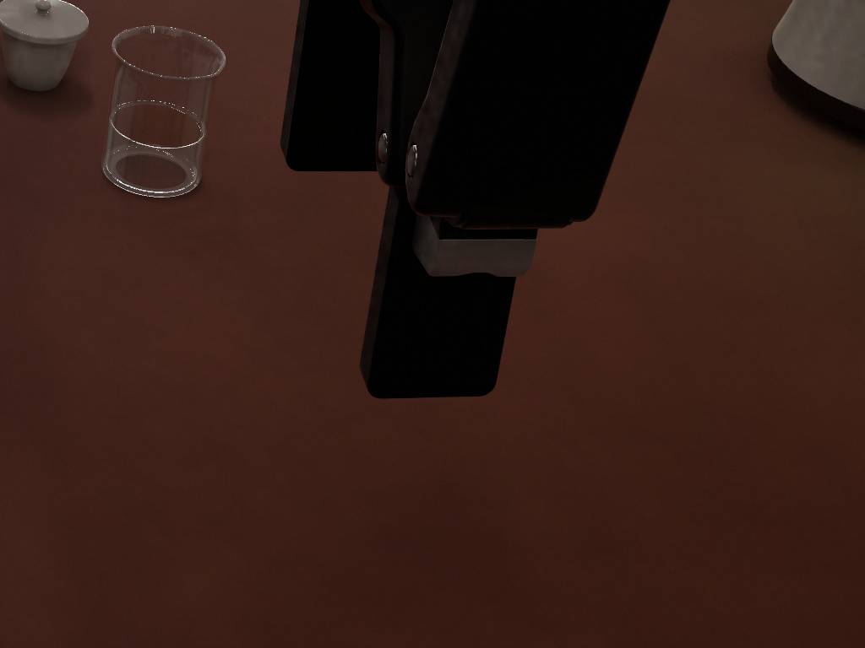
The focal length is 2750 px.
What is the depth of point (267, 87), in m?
1.550
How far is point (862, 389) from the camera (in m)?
1.385
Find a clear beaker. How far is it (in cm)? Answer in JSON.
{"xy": [176, 100], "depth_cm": 138.7}
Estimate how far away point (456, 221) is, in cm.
39.9
